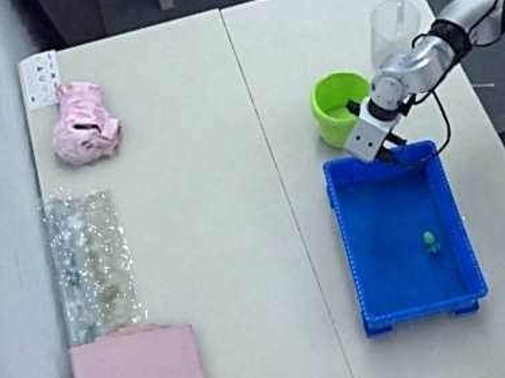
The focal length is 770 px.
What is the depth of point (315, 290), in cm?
127.8
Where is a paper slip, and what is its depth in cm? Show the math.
Pixel: (43, 93)
Endpoints: (24, 83), (59, 76)
Apparent size = √((59 - 24)² + (83 - 76)²) = 36 px
Real size ≈ 6.7 cm
Depth = focal length × real size / apparent size = 770 × 6.7 / 36 = 143.3 cm
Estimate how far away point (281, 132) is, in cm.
142.8
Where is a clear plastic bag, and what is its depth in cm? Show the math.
Pixel: (96, 236)
Endpoints: (51, 271), (128, 249)
Apparent size = √((128 - 51)² + (271 - 249)²) = 80 px
Real size ≈ 12.8 cm
Depth = focal length × real size / apparent size = 770 × 12.8 / 80 = 123.2 cm
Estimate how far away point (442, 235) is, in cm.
131.6
